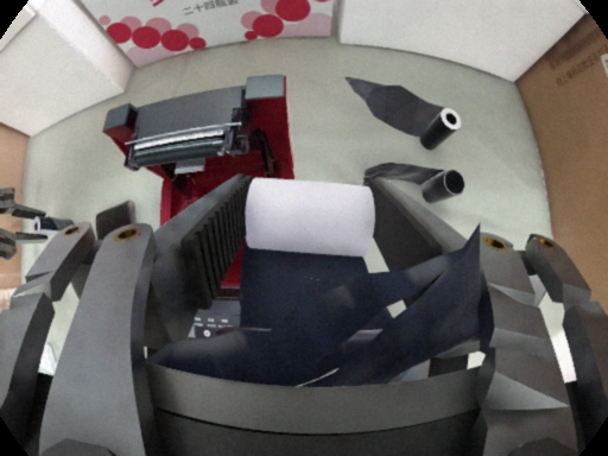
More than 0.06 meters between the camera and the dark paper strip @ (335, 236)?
Yes

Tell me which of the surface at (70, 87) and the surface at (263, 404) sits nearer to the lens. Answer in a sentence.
The nearer one is the surface at (263, 404).

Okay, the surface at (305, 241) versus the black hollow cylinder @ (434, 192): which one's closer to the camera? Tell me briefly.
Going with the surface at (305, 241).

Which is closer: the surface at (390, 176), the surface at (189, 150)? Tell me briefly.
The surface at (189, 150), I think.

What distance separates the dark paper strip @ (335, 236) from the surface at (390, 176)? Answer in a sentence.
They're about 0.182 meters apart.

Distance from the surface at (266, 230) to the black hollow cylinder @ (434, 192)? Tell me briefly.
Just about 0.217 meters.

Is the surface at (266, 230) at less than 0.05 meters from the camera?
No

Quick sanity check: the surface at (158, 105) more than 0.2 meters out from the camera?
No

